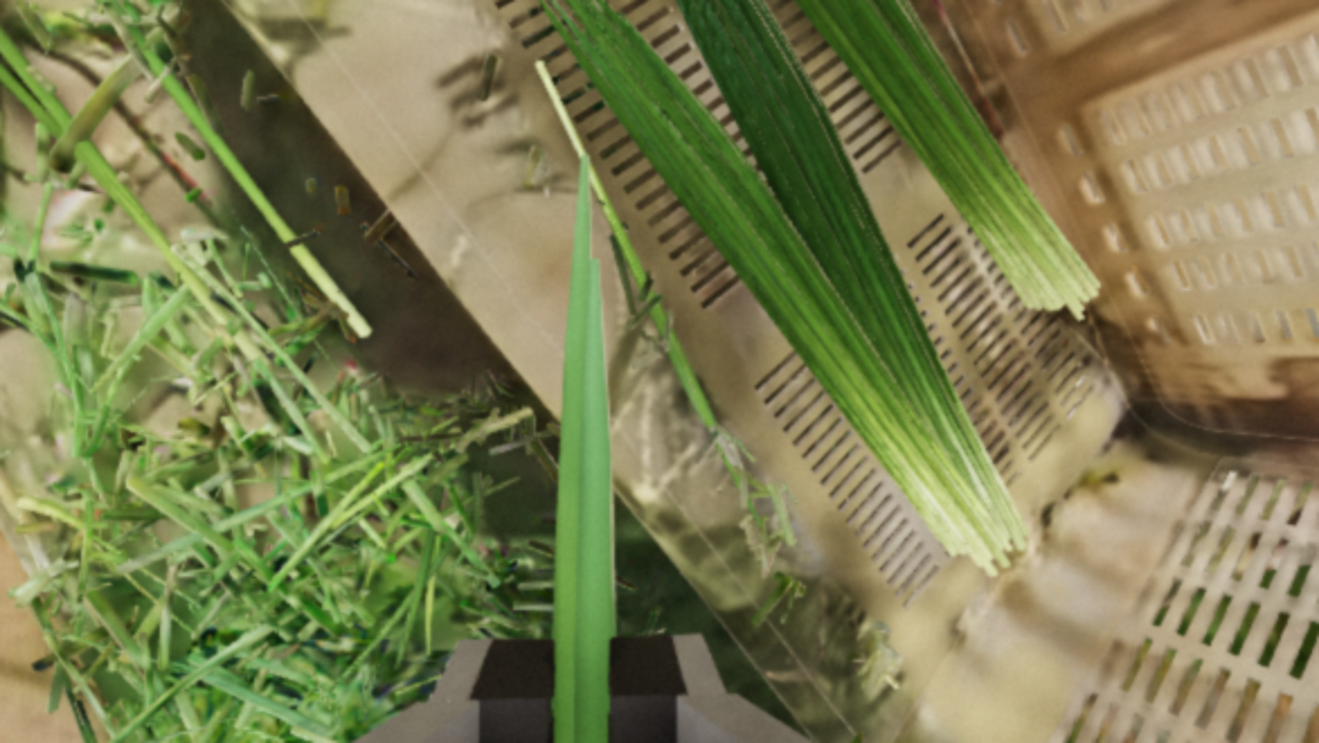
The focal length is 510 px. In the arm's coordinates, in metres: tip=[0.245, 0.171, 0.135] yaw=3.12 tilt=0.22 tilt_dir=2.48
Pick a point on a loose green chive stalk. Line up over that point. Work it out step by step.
Loose green chive stalk: at (21, 64)
Where the gripper would land: (529, 416)
Error right in the image ~ -0.221 m
Error up in the image ~ 0.163 m
Image right, in the arm's axes = (cos(yaw), sin(yaw)) = (cos(3.12), sin(3.12)) = (-1.000, 0.022)
Image up, in the arm's axes = (-sin(yaw), cos(yaw)) = (-0.022, -1.000)
Move = error right * image right + error up * image up = -0.221 * (-1.000, 0.022) + 0.163 * (-0.022, -1.000) = (0.217, -0.168) m
New position = tip + move = (0.245, 0.171) + (0.217, -0.168) = (0.462, 0.003) m
Distance to move = sqrt(0.217**2 + (-0.168)**2) = 0.274 m
Lined up already (within 0.02 m)? 0.274 >= 0.02, so no
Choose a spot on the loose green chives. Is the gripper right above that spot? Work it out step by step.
Loose green chives: at (262, 730)
Where the gripper would land: (529, 416)
Error right in the image ~ -0.135 m
Error up in the image ~ -0.161 m
Image right, in the arm's axes = (cos(yaw), sin(yaw)) = (cos(3.12), sin(3.12)) = (-1.000, 0.022)
Image up, in the arm's axes = (-sin(yaw), cos(yaw)) = (-0.022, -1.000)
Move = error right * image right + error up * image up = -0.135 * (-1.000, 0.022) + (-0.161) * (-0.022, -1.000) = (0.139, 0.158) m
New position = tip + move = (0.245, 0.171) + (0.139, 0.158) = (0.384, 0.329) m
Distance to move = sqrt(0.139**2 + 0.158**2) = 0.210 m
Lined up (within 0.02 m)? 0.210 >= 0.02, so no
